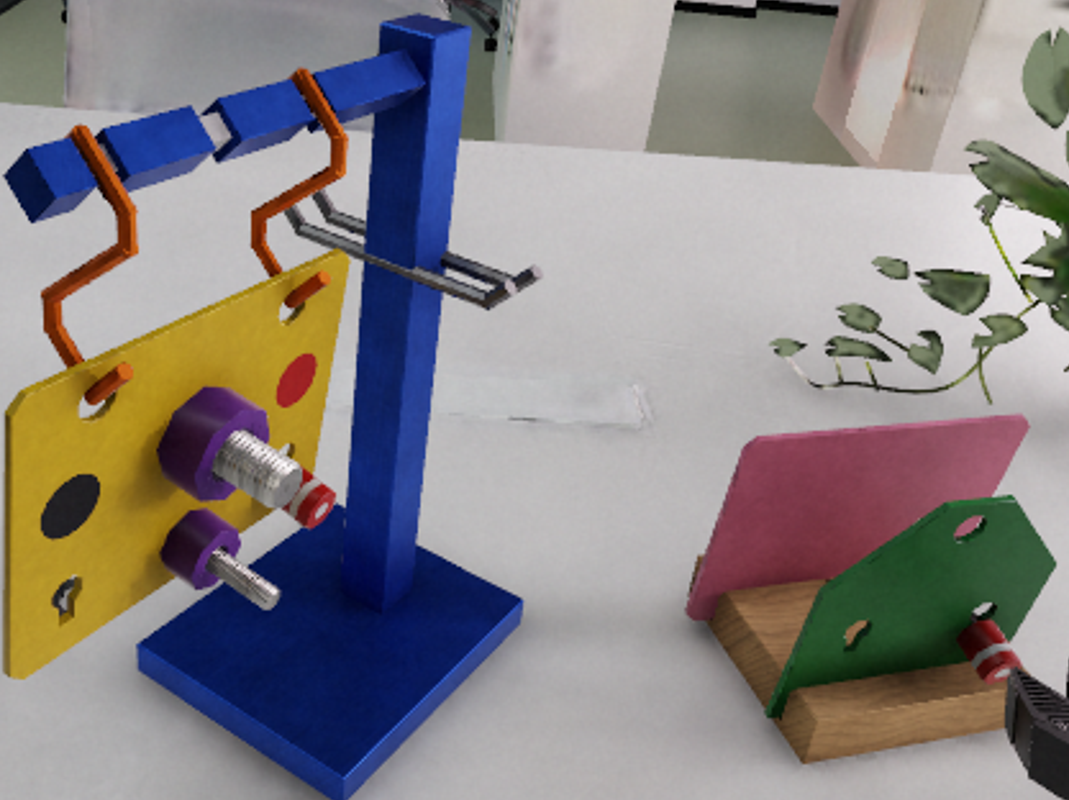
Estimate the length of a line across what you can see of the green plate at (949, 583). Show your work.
True size ≈ 15.6 cm
Edge pixels: (763, 714), (1038, 531)
Apparent size = √((1038 − 763)² + (714 − 531)²) = 330 px
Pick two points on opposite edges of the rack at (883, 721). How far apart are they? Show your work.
True size ≈ 3.4 cm
Edge pixels: (885, 674), (897, 745)
Apparent size = √((897 − 885)² + (745 − 674)²) = 72 px
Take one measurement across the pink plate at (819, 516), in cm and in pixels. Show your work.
True size ≈ 18.2 cm
Edge pixels: (710, 536), (1029, 427)
Apparent size = √((1029 − 710)² + (536 − 427)²) = 337 px
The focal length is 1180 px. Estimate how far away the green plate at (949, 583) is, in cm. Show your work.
Depth = focal length × true size ÷ apparent size = 1180 × 15.6 ÷ 330 = 55.8 cm
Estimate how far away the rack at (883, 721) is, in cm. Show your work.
Depth = focal length × true size ÷ apparent size = 1180 × 3.4 ÷ 72 = 55.7 cm
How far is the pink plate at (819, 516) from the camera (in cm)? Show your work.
Depth = focal length × true size ÷ apparent size = 1180 × 18.2 ÷ 337 = 63.7 cm
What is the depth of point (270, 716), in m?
0.542
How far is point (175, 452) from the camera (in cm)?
43.8
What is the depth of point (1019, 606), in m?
0.588
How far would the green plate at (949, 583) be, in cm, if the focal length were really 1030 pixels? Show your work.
Depth = focal length × true size ÷ apparent size = 1030 × 15.6 ÷ 330 = 48.7 cm
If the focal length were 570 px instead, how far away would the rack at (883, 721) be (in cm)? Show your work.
Depth = focal length × true size ÷ apparent size = 570 × 3.4 ÷ 72 = 26.9 cm
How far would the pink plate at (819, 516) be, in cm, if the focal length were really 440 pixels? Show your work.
Depth = focal length × true size ÷ apparent size = 440 × 18.2 ÷ 337 = 23.8 cm
